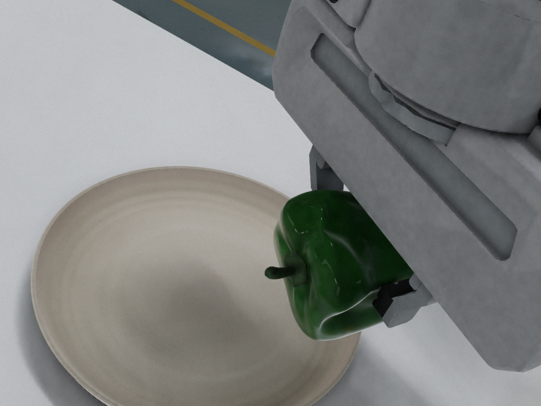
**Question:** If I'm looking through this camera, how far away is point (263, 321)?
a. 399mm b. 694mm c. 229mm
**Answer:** a

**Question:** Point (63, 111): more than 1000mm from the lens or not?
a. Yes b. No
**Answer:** b

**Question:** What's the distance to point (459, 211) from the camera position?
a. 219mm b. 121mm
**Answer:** a

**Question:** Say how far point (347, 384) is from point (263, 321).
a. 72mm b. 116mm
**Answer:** a

